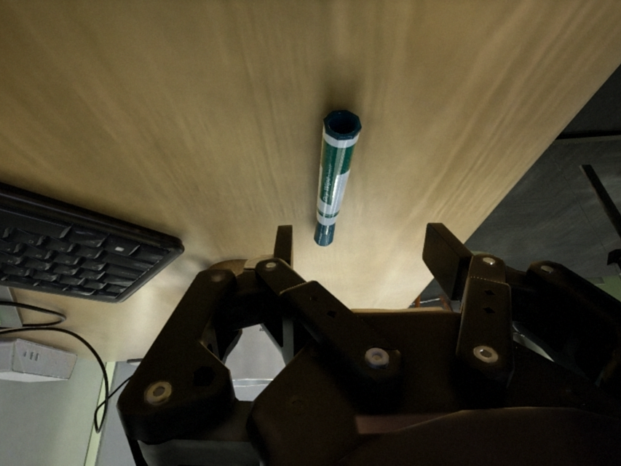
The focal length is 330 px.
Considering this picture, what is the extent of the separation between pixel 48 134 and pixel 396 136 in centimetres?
19.2

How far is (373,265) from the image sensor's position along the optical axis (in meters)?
0.37

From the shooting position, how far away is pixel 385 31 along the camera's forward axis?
13.8cm

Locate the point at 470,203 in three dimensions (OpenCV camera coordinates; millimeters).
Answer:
(130, -24, 266)

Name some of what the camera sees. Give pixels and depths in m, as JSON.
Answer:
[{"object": "white box", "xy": [22, 367], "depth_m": 0.558}, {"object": "black cable", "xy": [35, 326], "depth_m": 0.496}]

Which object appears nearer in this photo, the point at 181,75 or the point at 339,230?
the point at 181,75

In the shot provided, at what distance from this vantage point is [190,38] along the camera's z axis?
13.5cm

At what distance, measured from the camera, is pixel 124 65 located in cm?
14.4

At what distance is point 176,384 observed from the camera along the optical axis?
74 mm

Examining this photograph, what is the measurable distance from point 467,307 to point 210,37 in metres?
0.14

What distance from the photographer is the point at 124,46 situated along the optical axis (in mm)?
136

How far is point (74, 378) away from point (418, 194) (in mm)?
1030

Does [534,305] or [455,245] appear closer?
[534,305]

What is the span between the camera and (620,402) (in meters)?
0.08

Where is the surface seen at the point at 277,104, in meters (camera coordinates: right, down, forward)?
(-0.017, -0.066, 0.167)

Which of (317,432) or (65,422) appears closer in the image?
(317,432)

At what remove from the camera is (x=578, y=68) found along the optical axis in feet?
0.52

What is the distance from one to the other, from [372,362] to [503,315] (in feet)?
0.14
